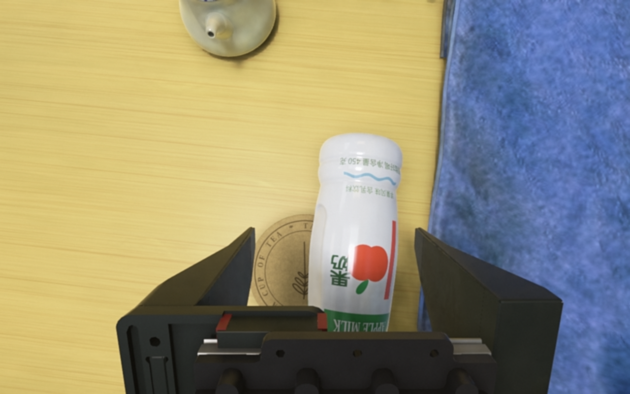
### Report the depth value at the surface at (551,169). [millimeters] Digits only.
266

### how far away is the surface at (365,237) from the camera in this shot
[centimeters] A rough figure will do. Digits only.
22

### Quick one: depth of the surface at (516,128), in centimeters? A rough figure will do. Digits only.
28

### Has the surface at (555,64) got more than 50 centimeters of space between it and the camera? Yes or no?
no

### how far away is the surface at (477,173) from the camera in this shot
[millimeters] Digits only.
279

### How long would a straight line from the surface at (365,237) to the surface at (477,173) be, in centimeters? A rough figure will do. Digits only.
13

